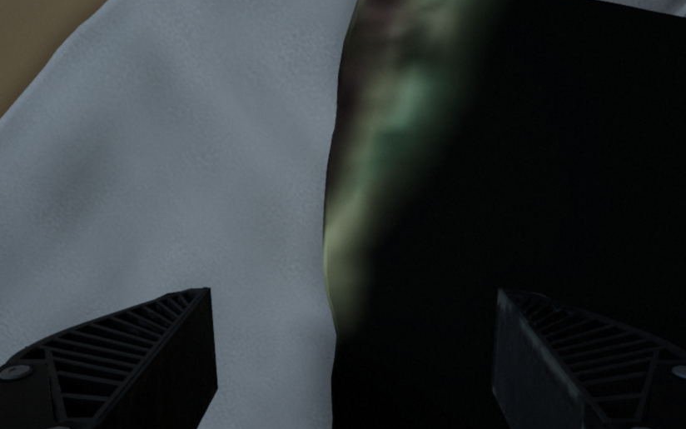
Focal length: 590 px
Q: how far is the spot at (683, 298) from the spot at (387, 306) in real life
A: 81 mm
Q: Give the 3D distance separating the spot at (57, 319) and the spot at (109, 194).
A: 42 mm
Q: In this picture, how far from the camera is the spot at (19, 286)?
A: 174 mm
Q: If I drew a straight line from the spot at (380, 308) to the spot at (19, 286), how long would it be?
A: 106 mm
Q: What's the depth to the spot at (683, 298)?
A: 157 mm
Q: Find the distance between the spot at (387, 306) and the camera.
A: 161 mm
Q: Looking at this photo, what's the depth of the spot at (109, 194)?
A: 168 mm
